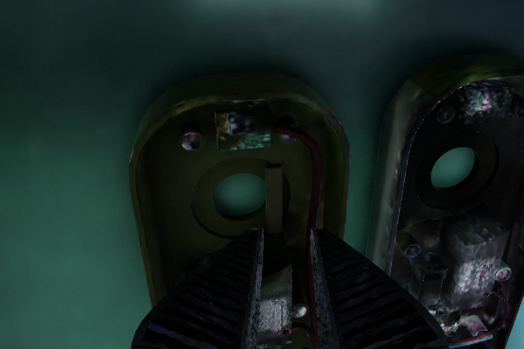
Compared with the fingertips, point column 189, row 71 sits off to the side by 3 centimeters to the left.
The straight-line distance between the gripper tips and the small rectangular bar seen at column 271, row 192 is 2 centimeters.
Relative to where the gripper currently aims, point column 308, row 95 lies 1 centimeter to the right and 5 centimeters up.
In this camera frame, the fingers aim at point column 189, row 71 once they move up.
